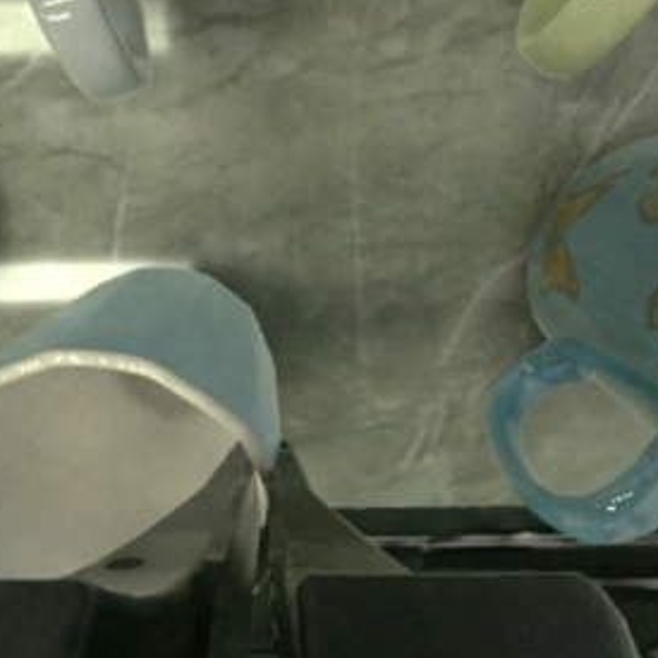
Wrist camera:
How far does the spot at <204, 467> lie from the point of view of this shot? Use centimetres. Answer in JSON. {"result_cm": 19.3}
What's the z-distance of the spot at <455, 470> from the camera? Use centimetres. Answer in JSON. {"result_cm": 25.9}
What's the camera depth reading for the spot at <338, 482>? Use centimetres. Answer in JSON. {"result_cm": 25.7}
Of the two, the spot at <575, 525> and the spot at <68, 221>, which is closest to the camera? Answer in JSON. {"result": "spot at <575, 525>"}
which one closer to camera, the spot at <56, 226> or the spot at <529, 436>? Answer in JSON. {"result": "spot at <56, 226>"}
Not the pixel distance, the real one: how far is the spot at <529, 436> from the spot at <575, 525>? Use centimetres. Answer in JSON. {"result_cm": 10.9}
